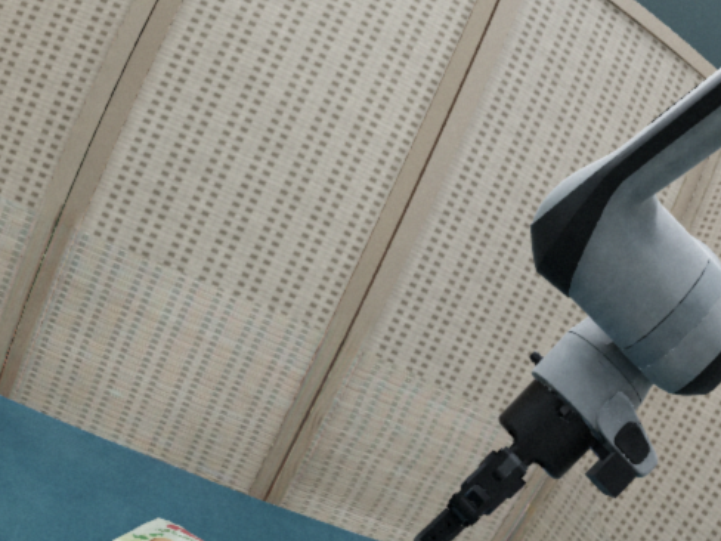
Between the surface at column 68, row 457 and the surface at column 142, row 175, the one more in the foreground is the surface at column 68, row 457.
The segment joining the surface at column 142, row 175 and the surface at column 358, row 82 has a length of 14 in.
The surface at column 532, row 510 sits 49 in from the camera.
